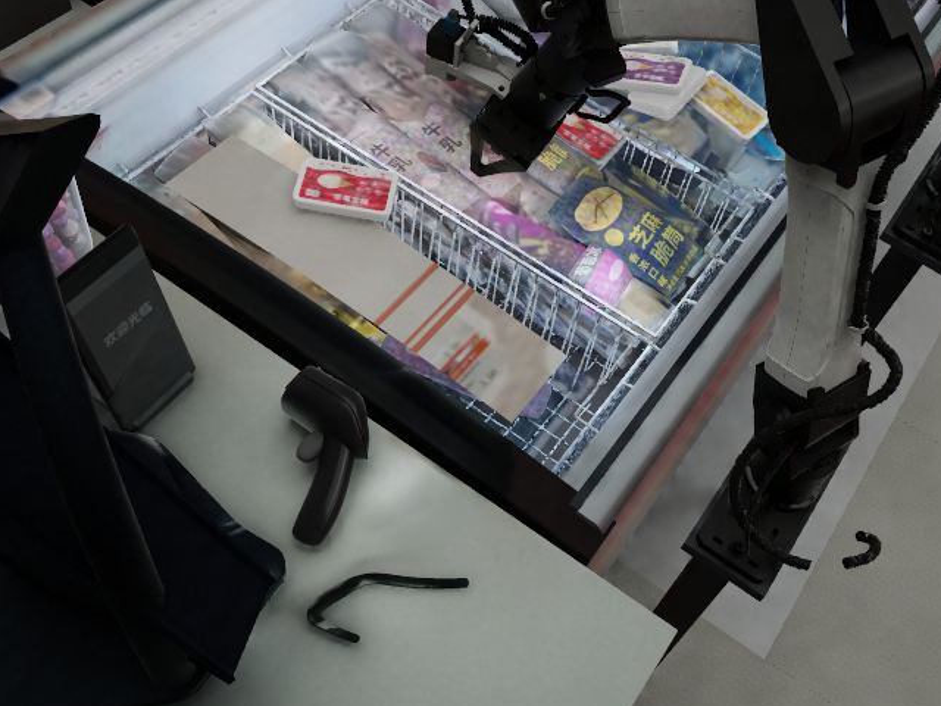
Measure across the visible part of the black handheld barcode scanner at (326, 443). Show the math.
Actual size: about 12.5 cm
Opposite edges: (321, 369), (333, 523)
Apparent size = sqrt((333 - 321)^2 + (523 - 369)^2) = 154 px
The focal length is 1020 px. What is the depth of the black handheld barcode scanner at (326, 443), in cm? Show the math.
Distance = focal length * actual size / apparent size = 1020 * 12.5 / 154 = 82.8 cm
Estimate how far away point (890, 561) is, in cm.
184.6
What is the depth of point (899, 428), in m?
2.010
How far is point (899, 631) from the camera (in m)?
1.774
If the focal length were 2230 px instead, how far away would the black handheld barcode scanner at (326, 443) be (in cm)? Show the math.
Distance = focal length * actual size / apparent size = 2230 * 12.5 / 154 = 181.0 cm
